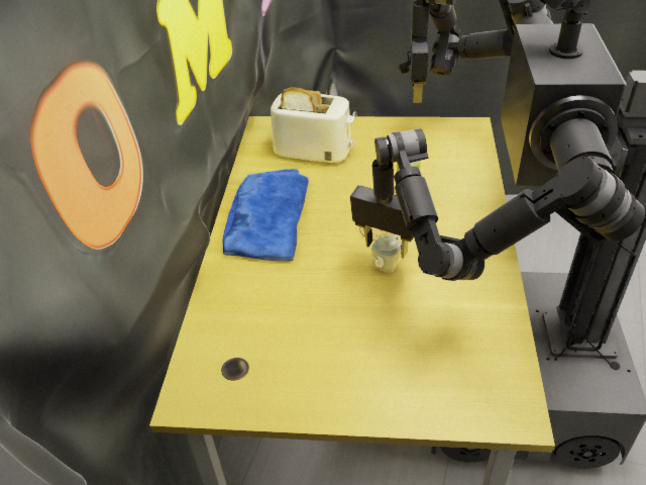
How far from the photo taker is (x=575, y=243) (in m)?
2.721

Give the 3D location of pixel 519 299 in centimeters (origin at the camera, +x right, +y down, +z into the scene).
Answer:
(46.4, 13.5, 149.8)

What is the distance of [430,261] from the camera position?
1.238m

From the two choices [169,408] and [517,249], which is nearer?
[169,408]

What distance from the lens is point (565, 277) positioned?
2.115 m

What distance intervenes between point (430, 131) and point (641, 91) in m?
0.773

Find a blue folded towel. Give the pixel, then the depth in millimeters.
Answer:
(255, 202), 1759 millimeters

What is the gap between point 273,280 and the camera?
5.191ft

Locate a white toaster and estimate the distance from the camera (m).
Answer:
(334, 133), 1.863 m

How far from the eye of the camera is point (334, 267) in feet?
5.273

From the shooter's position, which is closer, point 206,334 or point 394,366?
point 394,366

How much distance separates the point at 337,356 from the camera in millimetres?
1398

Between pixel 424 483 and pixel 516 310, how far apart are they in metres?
0.767

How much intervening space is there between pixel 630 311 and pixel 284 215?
4.912 feet

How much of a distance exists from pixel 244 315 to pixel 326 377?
0.265 meters

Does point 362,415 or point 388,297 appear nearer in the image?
point 362,415

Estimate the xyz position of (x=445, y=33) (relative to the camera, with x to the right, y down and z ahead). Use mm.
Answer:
(363, -617, 1874)

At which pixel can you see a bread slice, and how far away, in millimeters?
(306, 100), 1865 millimeters

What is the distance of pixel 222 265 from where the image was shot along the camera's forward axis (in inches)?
64.22

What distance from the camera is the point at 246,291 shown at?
1558 millimetres
